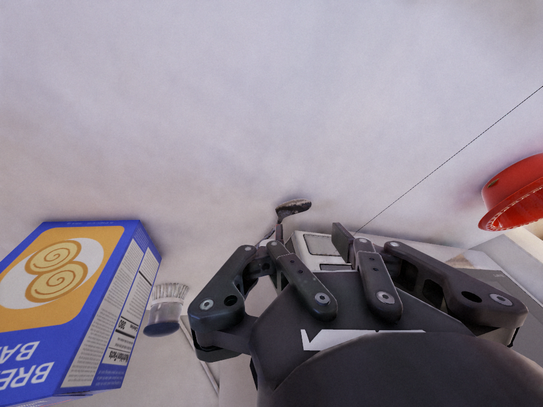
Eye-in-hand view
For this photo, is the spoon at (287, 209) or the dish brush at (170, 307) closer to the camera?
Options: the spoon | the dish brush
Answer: the spoon
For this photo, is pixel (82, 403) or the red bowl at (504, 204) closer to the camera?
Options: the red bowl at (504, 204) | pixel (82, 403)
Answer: the red bowl at (504, 204)
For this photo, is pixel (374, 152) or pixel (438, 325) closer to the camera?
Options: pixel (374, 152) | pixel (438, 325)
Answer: pixel (438, 325)
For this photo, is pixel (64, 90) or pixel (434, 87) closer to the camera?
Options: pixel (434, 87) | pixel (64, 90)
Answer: pixel (64, 90)
